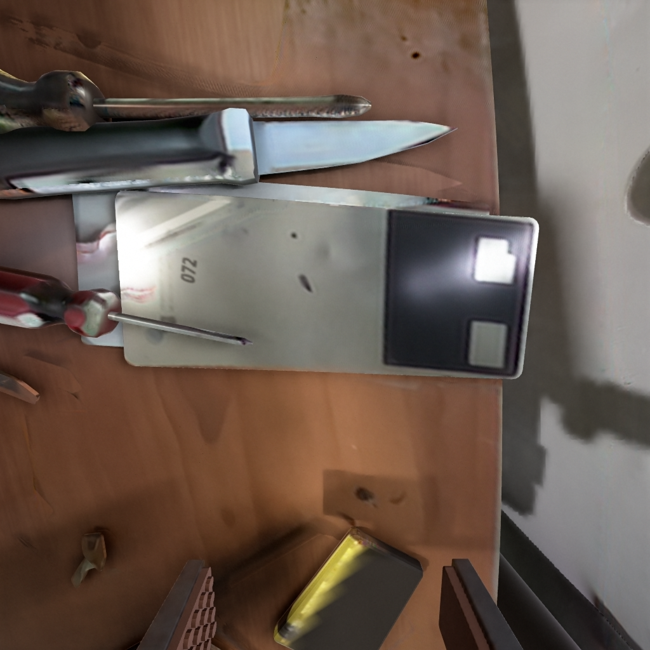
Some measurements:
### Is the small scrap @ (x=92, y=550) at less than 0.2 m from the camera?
yep

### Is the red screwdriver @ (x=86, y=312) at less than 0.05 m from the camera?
nope

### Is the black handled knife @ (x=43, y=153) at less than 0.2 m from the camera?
yep

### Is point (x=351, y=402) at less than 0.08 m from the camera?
nope

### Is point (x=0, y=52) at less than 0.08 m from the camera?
nope

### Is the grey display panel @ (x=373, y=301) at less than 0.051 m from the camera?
nope

